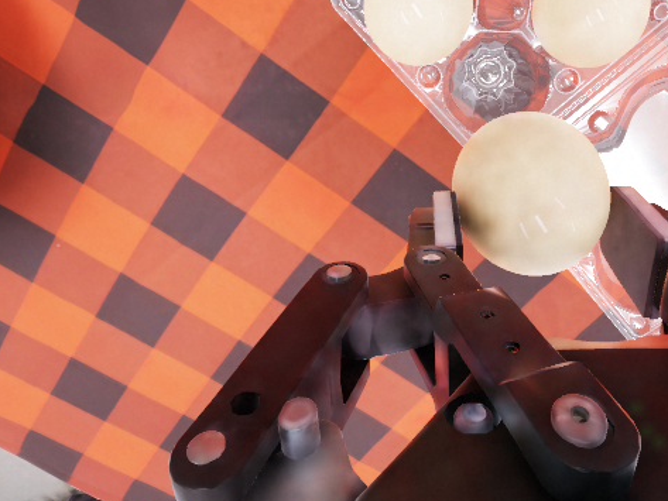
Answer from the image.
1. Please tell me whether the egg located at column 554, row 215 or the surface at column 78, row 340 is farther from the camera.
the surface at column 78, row 340
2. What's the camera's distance to the surface at column 285, row 44? Answer in metres.
approx. 0.272m
3. Where along the depth axis is the surface at column 148, row 373, counting from the camera? Answer in metres.
approx. 0.392m
4. Report the depth value at the surface at column 180, row 164. Answer in metres.
approx. 0.313m
5. What is the distance between the camera and the surface at column 387, row 115? Answer in metres.
approx. 0.282m
